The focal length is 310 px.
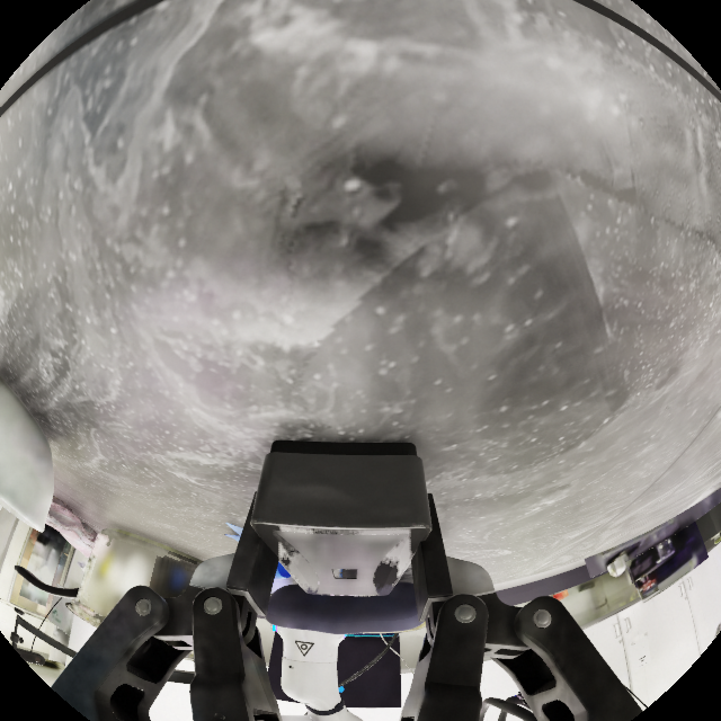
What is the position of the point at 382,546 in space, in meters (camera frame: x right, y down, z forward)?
(0.006, 0.055, 0.080)

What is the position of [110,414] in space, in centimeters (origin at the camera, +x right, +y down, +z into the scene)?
(-9.4, 2.0, 8.9)

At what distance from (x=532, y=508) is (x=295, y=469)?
0.138 meters

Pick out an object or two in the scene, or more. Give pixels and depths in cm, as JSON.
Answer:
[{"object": "black eraser", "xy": [366, 516], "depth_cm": 7.0}]

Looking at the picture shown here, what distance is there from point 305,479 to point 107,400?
0.255ft

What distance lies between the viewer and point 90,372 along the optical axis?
76 millimetres

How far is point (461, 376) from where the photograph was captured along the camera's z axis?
7.7 centimetres

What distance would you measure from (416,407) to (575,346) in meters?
0.048

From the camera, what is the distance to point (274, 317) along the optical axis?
0.215ft

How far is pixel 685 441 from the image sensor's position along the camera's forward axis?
11.6 centimetres

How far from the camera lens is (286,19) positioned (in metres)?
0.028

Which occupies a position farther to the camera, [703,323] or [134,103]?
[703,323]

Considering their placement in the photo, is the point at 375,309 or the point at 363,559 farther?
the point at 363,559

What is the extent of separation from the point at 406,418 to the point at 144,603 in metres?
0.089

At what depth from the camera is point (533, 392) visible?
0.081m

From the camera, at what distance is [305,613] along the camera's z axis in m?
0.200

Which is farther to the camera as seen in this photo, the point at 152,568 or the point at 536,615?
the point at 152,568

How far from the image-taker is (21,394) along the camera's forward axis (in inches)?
3.39
